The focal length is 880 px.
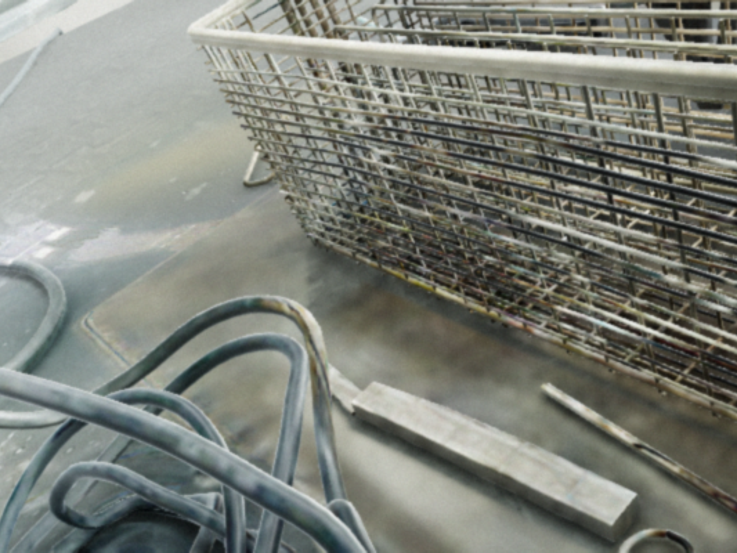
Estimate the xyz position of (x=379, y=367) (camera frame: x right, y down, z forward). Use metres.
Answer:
(0.005, 0.044, 0.430)

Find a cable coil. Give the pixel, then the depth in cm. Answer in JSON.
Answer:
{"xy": [105, 409], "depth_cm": 24.8}

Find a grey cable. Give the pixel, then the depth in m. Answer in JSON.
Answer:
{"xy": [36, 270], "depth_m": 0.655}

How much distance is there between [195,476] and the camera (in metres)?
0.411

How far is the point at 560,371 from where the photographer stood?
382mm

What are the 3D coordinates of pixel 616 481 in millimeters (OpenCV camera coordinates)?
(91, 75, 323)

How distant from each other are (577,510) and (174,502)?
0.139 m

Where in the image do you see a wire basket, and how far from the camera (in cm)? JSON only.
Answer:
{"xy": [578, 73], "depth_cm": 25.9}

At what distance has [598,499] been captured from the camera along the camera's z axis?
30.7 cm

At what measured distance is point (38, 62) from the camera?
136.0 cm

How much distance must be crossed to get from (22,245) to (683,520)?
601 millimetres

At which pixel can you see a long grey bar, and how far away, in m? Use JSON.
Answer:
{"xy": [549, 491], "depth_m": 0.317}

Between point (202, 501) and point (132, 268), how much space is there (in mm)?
309

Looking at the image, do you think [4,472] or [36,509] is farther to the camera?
[4,472]

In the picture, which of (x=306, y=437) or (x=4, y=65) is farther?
(x=4, y=65)

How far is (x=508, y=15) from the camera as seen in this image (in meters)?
0.487

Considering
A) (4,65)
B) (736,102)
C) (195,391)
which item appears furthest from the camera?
(4,65)

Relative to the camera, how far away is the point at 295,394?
31.3cm

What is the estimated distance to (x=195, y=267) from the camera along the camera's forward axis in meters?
0.590

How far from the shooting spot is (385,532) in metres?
0.342

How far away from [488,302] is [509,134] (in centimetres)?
14.7
